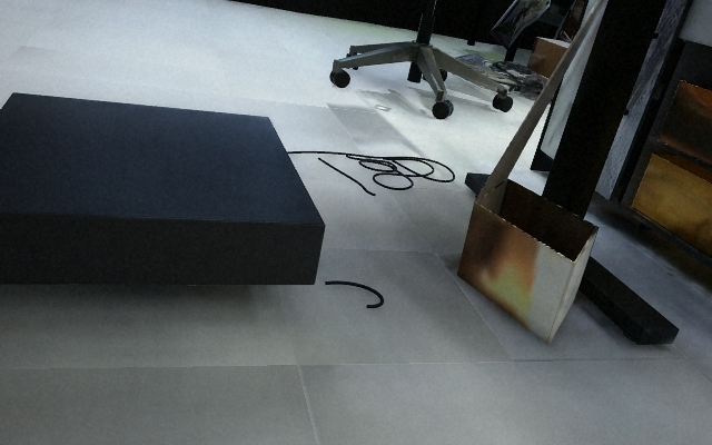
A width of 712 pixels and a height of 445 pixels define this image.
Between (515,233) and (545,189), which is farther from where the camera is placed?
(545,189)

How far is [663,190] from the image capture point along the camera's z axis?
1232 millimetres

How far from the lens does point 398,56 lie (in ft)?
7.135

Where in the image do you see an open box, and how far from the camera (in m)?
(521, 266), 0.897 m

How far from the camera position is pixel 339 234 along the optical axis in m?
1.075

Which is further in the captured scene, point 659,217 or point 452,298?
point 659,217

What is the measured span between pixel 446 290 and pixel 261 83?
1231mm

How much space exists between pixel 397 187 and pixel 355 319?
0.551 m

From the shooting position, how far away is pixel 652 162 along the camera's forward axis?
126.2cm

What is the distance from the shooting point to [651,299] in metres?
1.072

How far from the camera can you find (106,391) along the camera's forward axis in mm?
635

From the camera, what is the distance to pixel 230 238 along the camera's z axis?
71.8cm

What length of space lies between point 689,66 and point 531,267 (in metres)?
0.652

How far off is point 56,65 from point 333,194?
1.010m

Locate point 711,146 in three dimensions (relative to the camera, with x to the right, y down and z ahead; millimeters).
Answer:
(658, -141, 1120)

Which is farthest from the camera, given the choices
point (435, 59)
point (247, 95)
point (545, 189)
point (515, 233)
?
point (435, 59)

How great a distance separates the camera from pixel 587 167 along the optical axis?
1.047 metres

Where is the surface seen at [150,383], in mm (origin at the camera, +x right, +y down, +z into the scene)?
(-223, 175, 657)
